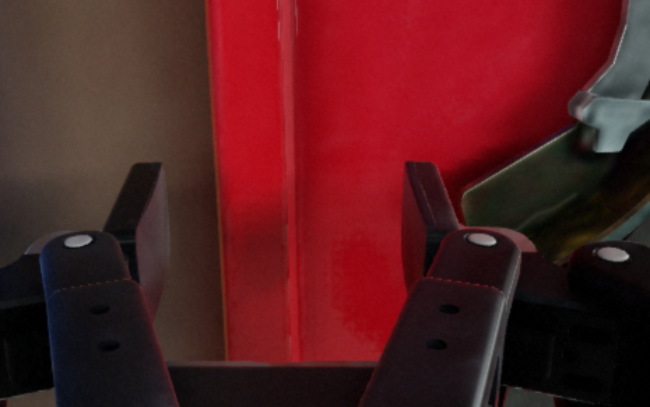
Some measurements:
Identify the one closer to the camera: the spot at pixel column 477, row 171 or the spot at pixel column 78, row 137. the spot at pixel column 78, row 137
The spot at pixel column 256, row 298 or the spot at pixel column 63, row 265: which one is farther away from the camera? the spot at pixel column 256, row 298
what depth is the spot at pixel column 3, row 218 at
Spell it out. twenty-one centimetres
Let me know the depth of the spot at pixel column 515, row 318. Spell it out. thirteen centimetres
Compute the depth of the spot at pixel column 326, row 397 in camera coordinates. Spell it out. ten centimetres
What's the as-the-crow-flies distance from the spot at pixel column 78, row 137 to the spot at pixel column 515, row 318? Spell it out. twelve centimetres
